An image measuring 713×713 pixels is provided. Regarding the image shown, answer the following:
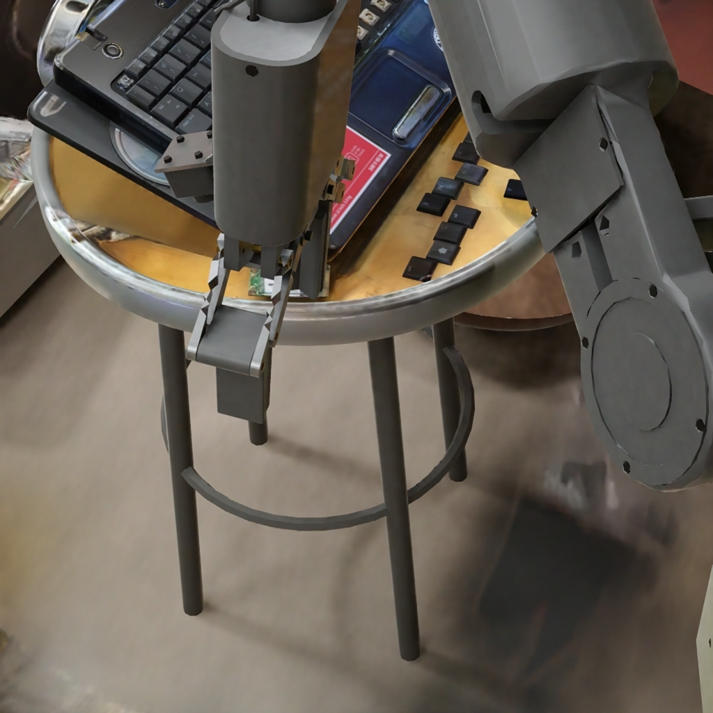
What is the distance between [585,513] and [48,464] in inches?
21.56

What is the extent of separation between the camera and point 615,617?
1367 mm

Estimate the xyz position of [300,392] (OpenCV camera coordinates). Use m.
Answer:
(-0.060, 0.038, 1.567)

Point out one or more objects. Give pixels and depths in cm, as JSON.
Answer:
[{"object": "black keycap", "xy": [436, 202], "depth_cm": 95.7}, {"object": "arrow keycap", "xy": [445, 254], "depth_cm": 92.4}]

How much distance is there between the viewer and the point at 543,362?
1582 millimetres

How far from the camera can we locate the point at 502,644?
1.35m

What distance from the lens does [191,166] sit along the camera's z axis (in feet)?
2.14

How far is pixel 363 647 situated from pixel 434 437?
0.841 ft

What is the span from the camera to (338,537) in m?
1.44

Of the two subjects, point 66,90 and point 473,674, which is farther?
point 473,674

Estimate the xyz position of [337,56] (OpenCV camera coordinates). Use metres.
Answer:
(-0.008, -0.123, 0.605)

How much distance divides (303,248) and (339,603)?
0.71m

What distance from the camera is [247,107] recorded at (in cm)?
57.7

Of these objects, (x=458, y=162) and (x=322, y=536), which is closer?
(x=458, y=162)

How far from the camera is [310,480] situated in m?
1.49

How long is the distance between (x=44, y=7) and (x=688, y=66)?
727 mm

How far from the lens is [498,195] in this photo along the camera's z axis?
0.96 metres

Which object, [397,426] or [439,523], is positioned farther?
[439,523]
